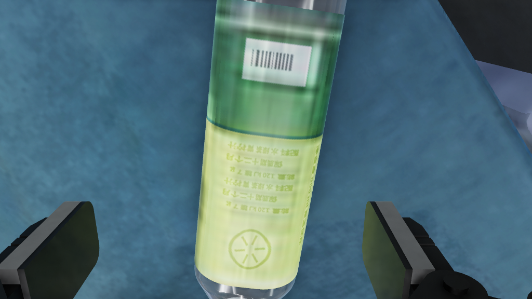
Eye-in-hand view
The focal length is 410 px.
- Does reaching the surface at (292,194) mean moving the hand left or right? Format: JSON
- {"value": "right"}
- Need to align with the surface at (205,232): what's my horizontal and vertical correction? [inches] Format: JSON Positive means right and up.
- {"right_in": -0.8, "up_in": -1.7}
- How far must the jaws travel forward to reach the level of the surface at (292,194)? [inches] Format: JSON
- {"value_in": 2.3}
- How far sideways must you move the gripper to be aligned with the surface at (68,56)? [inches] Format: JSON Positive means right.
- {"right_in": -4.0}
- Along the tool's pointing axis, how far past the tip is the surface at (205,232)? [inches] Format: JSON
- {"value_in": 2.5}
